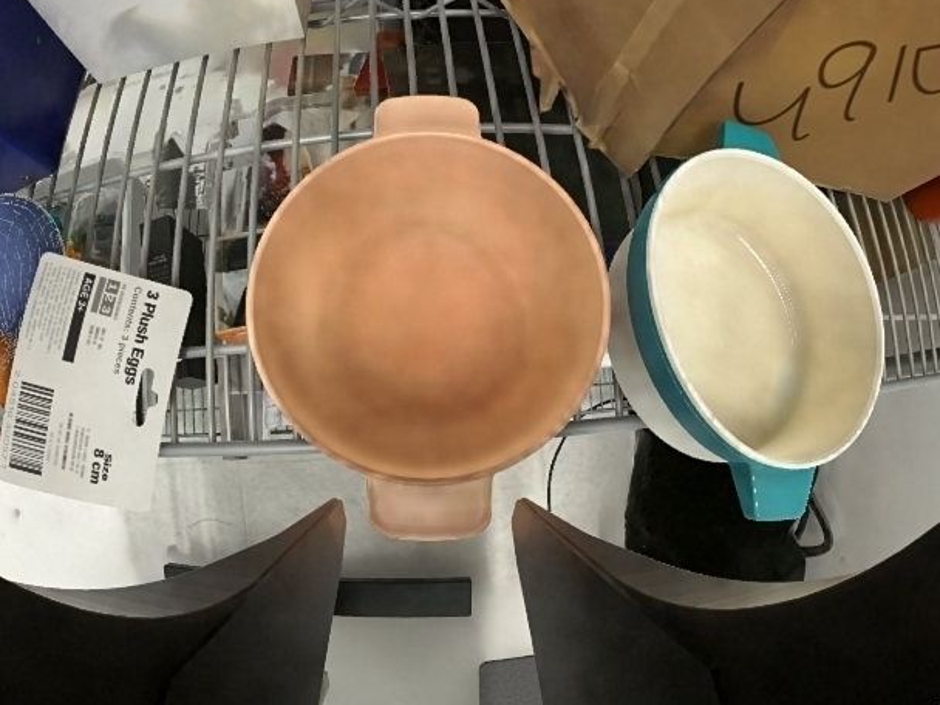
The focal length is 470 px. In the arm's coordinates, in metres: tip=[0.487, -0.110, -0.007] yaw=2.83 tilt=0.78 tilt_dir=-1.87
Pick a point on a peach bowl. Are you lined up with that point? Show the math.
Peach bowl: pixel (472, 283)
Spot straight below the gripper: (428, 500)
Error right in the image ≈ 0.018 m
Error up in the image ≈ 0.081 m
Image right, in the arm's axes = (cos(yaw), sin(yaw)) = (cos(2.83), sin(2.83)) = (-0.952, 0.307)
Image up, in the arm's axes = (-sin(yaw), cos(yaw)) = (-0.307, -0.952)
Move = error right · image right + error up · image up = 0.018 · (-0.952, 0.307) + 0.081 · (-0.307, -0.952) = (-0.042, -0.072) m
Target = tip + move = (0.487, -0.110) + (-0.042, -0.072) = (0.445, -0.182) m
Length of the move = √((-0.042)² + (-0.072)²) = 0.083 m
Lined up (within 0.02 m)? 0.083 ≥ 0.02, so no
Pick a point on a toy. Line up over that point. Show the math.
Toy: pixel (82, 337)
Spot straight below the gripper: (428, 500)
Error right in the image ≈ -0.148 m
Error up in the image ≈ 0.055 m
Image right, in the arm's axes = (cos(yaw), sin(yaw)) = (cos(2.83), sin(2.83)) = (-0.952, 0.307)
Image up, in the arm's axes = (-sin(yaw), cos(yaw)) = (-0.307, -0.952)
Move = error right · image right + error up · image up = -0.148 · (-0.952, 0.307) + 0.055 · (-0.307, -0.952) = (0.124, -0.098) m
Target = tip + move = (0.487, -0.110) + (0.124, -0.098) = (0.611, -0.208) m
Length of the move = √(0.124² + (-0.098)²) = 0.158 m
Lined up to begin with (within 0.02 m)? 0.158 ≥ 0.02, so no
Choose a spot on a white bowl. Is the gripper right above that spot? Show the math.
White bowl: pixel (764, 326)
Spot straight below the gripper: (428, 500)
Error right in the image ≈ 0.167 m
Error up in the image ≈ 0.066 m
Image right, in the arm's axes = (cos(yaw), sin(yaw)) = (cos(2.83), sin(2.83)) = (-0.952, 0.307)
Image up, in the arm's axes = (-sin(yaw), cos(yaw)) = (-0.307, -0.952)
Move = error right · image right + error up · image up = 0.167 · (-0.952, 0.307) + 0.066 · (-0.307, -0.952) = (-0.179, -0.012) m
Target = tip + move = (0.487, -0.110) + (-0.179, -0.012) = (0.308, -0.122) m
Length of the move = √((-0.179)² + (-0.012)²) = 0.179 m
Lined up (within 0.02 m)? 0.179 ≥ 0.02, so no
